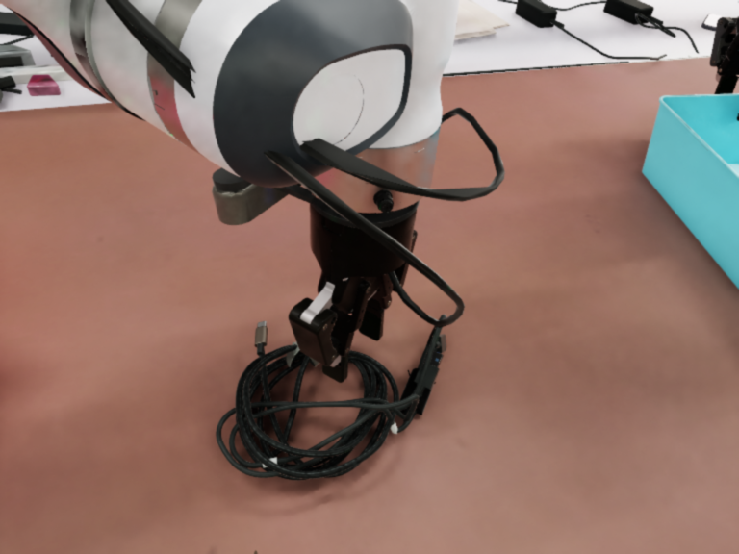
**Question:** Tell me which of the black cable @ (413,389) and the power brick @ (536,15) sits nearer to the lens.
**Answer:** black cable

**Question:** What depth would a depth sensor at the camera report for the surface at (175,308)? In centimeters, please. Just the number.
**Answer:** 58.7

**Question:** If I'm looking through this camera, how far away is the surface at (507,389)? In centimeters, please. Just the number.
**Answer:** 53.7

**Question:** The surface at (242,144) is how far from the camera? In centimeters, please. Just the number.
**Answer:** 25.2

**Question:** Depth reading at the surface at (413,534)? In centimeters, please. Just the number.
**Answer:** 43.9

